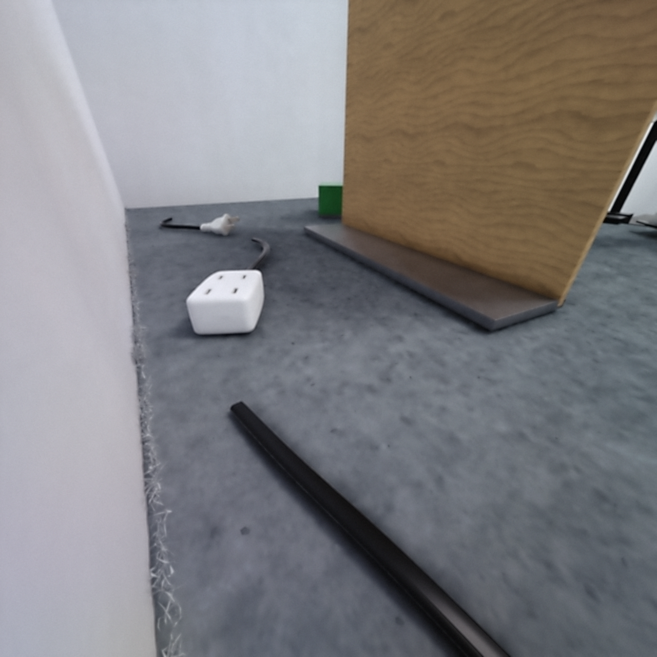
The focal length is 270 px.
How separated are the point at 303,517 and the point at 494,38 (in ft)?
0.808

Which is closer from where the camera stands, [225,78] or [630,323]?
[630,323]

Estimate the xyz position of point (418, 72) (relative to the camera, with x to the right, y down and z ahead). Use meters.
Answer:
(0.066, -0.190, 0.202)

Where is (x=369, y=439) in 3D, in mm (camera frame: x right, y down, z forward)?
(13, 34, 84)

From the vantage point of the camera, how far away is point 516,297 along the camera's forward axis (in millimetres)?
155

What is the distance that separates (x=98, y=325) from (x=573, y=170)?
210 mm

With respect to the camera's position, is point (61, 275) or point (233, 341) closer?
point (61, 275)

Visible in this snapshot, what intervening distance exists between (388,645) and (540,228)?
187mm

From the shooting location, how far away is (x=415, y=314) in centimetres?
15.4

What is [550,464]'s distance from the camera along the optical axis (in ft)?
0.254

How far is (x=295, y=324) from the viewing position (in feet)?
0.474

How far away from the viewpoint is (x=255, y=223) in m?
0.398

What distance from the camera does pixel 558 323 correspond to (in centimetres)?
14.7

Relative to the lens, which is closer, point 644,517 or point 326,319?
point 644,517

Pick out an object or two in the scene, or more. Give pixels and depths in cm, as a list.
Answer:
- white socket [232, 311]: 12.7 cm

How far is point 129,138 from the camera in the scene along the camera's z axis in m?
0.491

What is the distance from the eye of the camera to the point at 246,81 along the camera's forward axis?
0.547 metres

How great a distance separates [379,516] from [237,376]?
0.230 feet
